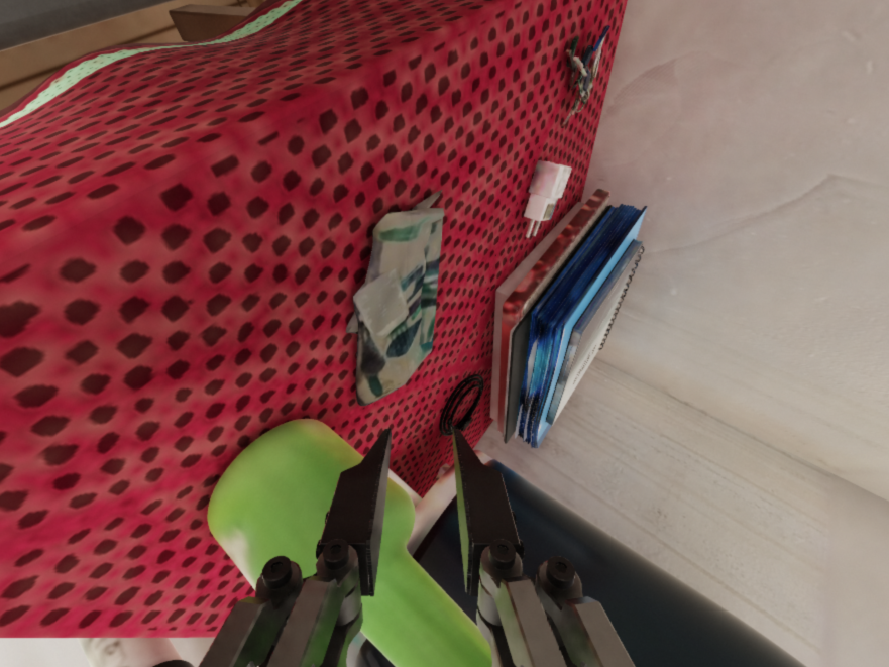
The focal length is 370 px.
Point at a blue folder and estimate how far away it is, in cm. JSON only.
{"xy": [632, 235], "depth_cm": 45.4}
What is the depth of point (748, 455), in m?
0.637
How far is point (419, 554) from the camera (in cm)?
30.3
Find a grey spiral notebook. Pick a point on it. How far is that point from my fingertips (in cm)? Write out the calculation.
Where the fingertips would meet: at (421, 434), depth ≈ 15.6 cm
Grey spiral notebook: at (591, 313), depth ≈ 40.2 cm
Forward = object depth − fingertip depth = 40.2 − 15.6 = 24.6 cm
Right of the fingertips ≈ 18.0 cm
Down from the fingertips ≈ -5.8 cm
Total distance = √(forward² + right² + down²) = √(24.6² + 18.0² + (-5.8)²) = 31.0 cm
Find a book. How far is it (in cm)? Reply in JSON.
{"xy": [550, 248], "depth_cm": 41.3}
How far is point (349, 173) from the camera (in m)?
0.181
